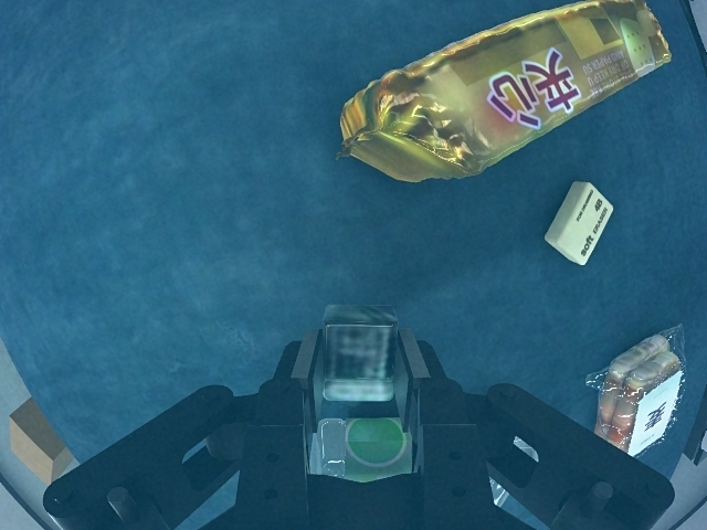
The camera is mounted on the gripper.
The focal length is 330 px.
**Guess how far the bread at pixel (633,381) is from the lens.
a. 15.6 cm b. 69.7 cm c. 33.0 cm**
a. 15.6 cm

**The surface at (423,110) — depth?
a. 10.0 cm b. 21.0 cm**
a. 10.0 cm

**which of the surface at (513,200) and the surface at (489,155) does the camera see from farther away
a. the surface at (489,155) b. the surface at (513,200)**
b. the surface at (513,200)

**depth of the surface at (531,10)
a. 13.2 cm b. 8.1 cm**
a. 13.2 cm

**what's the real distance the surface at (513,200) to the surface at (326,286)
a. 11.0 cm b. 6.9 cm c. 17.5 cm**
a. 11.0 cm

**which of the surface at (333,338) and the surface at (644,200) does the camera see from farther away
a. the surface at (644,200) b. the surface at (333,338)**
a. the surface at (644,200)

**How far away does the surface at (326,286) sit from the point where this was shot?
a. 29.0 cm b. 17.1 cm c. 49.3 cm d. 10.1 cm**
b. 17.1 cm

